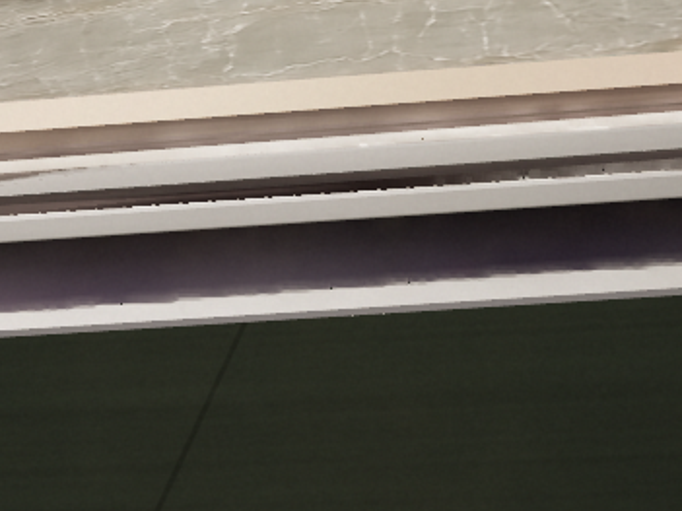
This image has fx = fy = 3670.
Input: How far is point (32, 39) from me, looking through this camera in metres?
Output: 1.43 m
Input: does point (506, 121) exceed 0.8 m in distance from the camera
Answer yes or no.
Output: yes
Input: From this vantage point, how far off is point (67, 47) in metres?
Output: 1.42 m
Input: Is point (583, 168) more than 0.6 m from where the picture was taken? Answer yes or no.
Output: yes
Input: the camera and point (298, 247) more than 2 m apart? Answer yes or no.
Output: no
Input: Need depth of point (673, 111) from the camera. (Unit: metres)
Output: 1.32 m
Input: What distance separates point (290, 129) from the camera in metres?
Output: 1.35 m
Input: Estimate the true distance between point (506, 121) and point (673, 111). (Unit: metres)
Output: 0.06 m
